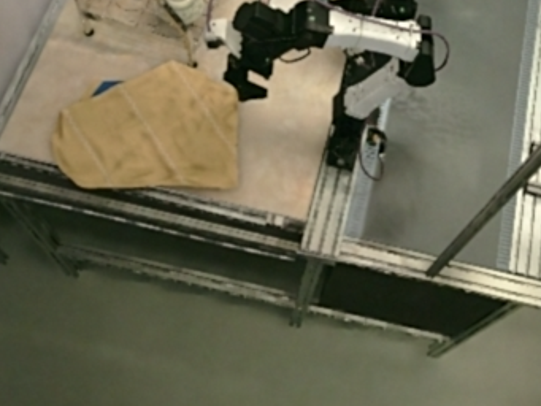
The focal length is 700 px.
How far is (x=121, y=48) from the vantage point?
1801 millimetres

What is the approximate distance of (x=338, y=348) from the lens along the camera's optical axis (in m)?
2.482

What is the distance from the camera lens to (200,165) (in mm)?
1684

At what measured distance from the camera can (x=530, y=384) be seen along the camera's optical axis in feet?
8.028

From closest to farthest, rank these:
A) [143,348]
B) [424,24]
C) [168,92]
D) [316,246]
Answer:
1. [424,24]
2. [316,246]
3. [168,92]
4. [143,348]

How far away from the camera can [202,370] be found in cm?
245.1

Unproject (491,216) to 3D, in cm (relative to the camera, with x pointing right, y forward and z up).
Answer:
(39.0, 120.8, -2.5)

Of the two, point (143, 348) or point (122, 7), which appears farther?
point (143, 348)

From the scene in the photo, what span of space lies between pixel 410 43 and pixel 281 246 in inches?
23.71

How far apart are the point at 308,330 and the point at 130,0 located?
1.258 m

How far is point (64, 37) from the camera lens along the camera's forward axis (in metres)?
1.806

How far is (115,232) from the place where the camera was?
261.0 cm

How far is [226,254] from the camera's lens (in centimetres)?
259.1

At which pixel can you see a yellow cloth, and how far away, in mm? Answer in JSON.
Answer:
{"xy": [108, 141], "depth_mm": 1696}

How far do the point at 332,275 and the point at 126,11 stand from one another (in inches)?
33.20

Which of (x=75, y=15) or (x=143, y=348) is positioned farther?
(x=143, y=348)

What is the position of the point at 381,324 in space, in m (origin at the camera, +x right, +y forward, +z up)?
(0.350, 2.201, -0.379)

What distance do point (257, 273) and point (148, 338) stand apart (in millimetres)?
418
